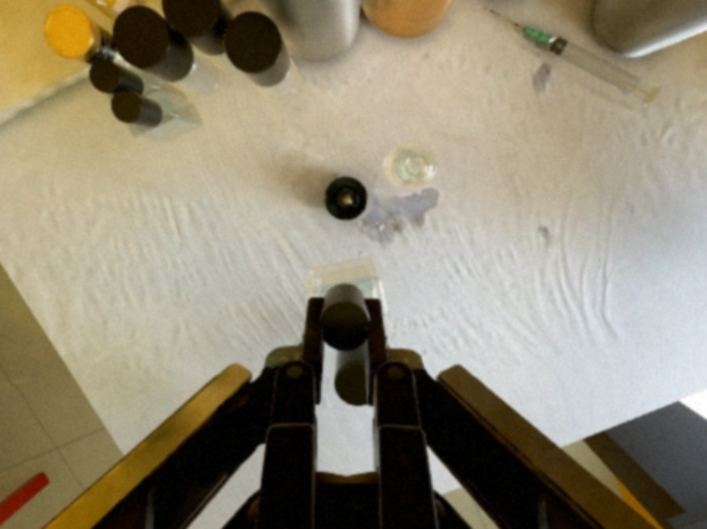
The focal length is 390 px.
State the lateral offset of the clear syringe with respect to the gripper tips. Report lengths in centimeters. Tell me briefly.

Estimate: 21.3 centimeters to the right.

How far must the end effector move forward until its tips are level with the clear syringe (centimeters)? Tell me briefly.

About 18.7 centimeters, forward only.

